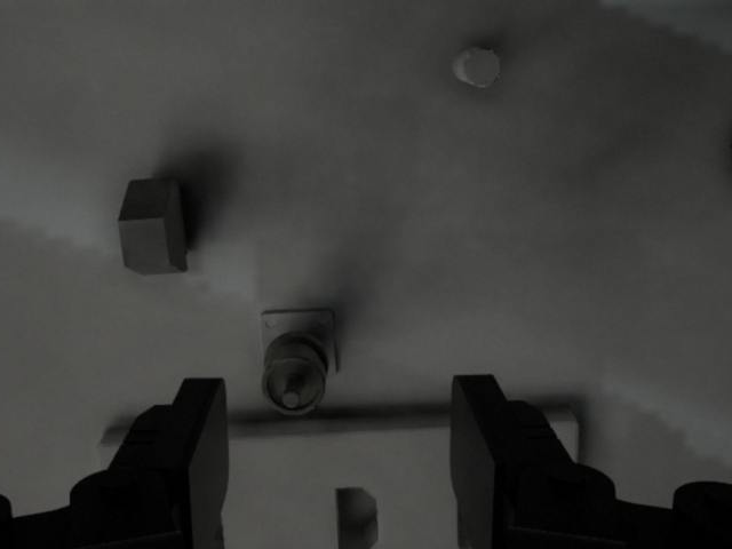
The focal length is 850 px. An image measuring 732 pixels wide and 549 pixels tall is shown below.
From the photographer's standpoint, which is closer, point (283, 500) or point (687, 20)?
point (687, 20)

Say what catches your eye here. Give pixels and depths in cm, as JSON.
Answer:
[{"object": "small gray block", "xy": [150, 217], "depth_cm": 17.1}]

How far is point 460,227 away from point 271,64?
0.187 ft

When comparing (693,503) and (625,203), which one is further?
(625,203)

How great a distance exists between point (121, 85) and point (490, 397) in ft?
0.356

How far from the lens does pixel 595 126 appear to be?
0.194 m

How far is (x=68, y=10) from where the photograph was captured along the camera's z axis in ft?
0.602

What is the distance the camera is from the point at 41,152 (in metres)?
0.192

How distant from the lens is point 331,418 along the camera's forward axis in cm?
21.1

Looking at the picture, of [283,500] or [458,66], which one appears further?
[283,500]

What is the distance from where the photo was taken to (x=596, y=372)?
210 millimetres

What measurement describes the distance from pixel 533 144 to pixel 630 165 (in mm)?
23

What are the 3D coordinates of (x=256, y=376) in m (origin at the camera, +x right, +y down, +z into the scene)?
(-0.027, 0.025, 0.208)

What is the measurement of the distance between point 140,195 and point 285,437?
0.223 feet

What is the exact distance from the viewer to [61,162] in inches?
7.58

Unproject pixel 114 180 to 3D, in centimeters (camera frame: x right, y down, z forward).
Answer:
(-5.8, -2.2, 19.4)

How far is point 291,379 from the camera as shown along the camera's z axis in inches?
7.08

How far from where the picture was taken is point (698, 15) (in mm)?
188
